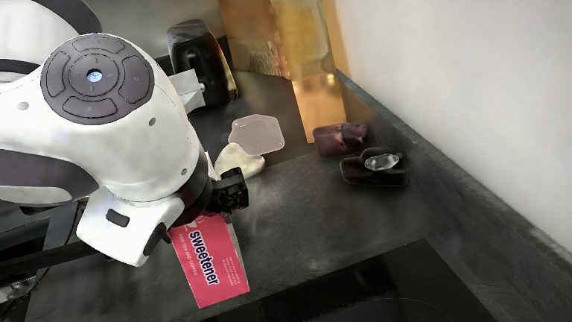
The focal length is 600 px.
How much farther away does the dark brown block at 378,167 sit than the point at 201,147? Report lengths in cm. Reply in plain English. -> About 38.9 centimeters.
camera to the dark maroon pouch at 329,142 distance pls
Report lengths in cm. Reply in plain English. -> The dark maroon pouch at 329,142 sits about 110.6 centimeters away.
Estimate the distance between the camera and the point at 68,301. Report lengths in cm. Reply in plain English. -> It's about 93.9 centimeters away.
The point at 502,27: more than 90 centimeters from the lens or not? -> Nope
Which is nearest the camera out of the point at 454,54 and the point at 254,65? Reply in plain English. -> The closer one is the point at 454,54.
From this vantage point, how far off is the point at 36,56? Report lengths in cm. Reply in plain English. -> Roughly 44.9 centimeters from the viewpoint.
